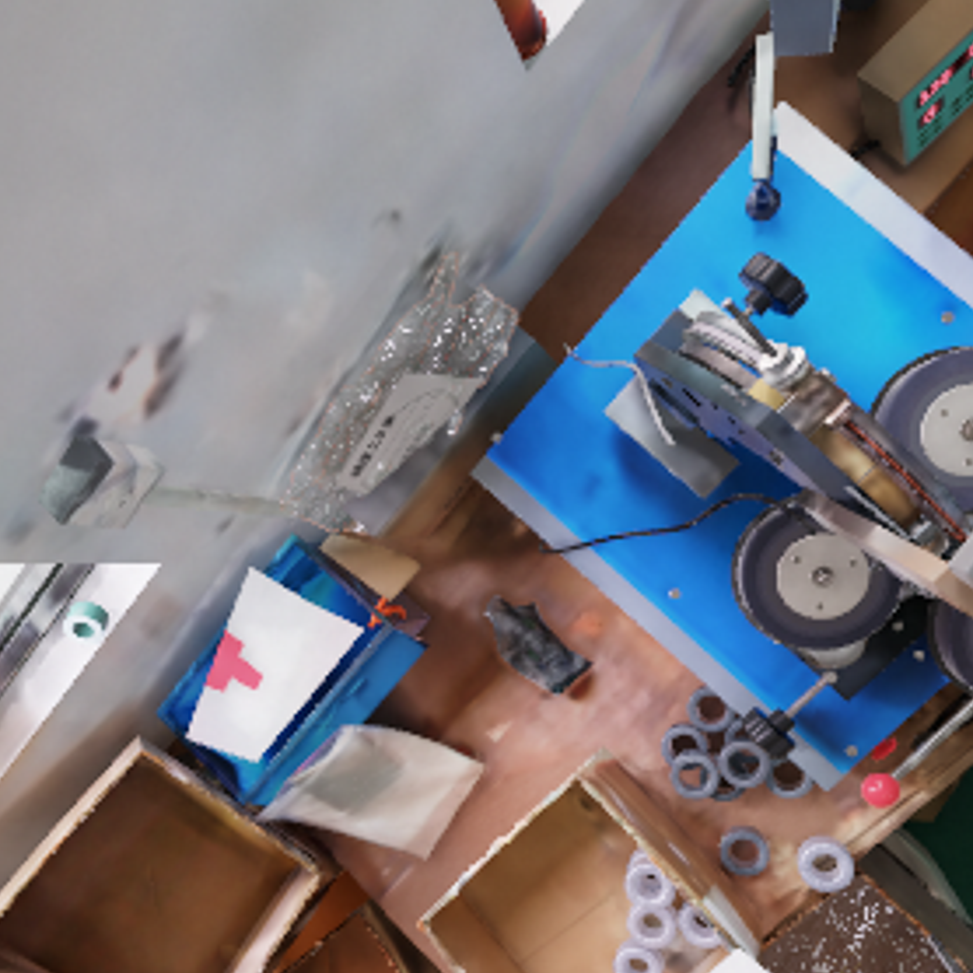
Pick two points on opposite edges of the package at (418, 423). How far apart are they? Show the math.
Actual size ≈ 38.1 cm
Endpoints: (329, 552), (503, 301)
Apparent size = √((503 − 329)² + (552 − 301)²) = 305 px
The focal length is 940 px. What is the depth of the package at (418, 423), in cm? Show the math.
Depth = focal length × actual size ÷ apparent size = 940 × 38.1 ÷ 305 = 117.4 cm
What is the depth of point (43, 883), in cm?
129.5
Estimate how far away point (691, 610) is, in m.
1.062
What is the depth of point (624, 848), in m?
1.321
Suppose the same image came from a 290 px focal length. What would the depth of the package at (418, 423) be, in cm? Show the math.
Depth = focal length × actual size ÷ apparent size = 290 × 38.1 ÷ 305 = 36.2 cm
